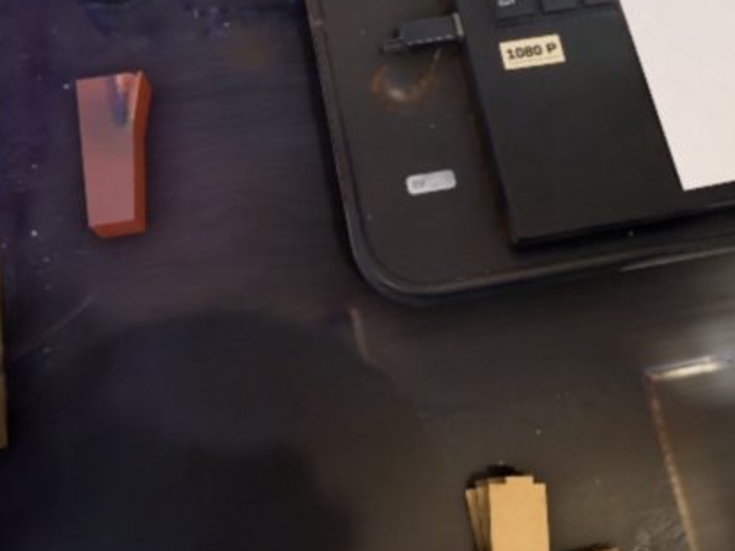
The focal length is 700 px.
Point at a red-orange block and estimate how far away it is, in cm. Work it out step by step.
Pixel: (112, 137)
Edge pixels: (112, 74), (126, 233)
Apparent size = √((126 - 112)² + (233 - 74)²) = 160 px
True size ≈ 7.0 cm
Distance = focal length × true size / apparent size = 700 × 7.0 / 160 = 30.6 cm
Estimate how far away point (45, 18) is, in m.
0.325
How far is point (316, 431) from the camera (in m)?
0.284
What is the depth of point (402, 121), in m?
0.294
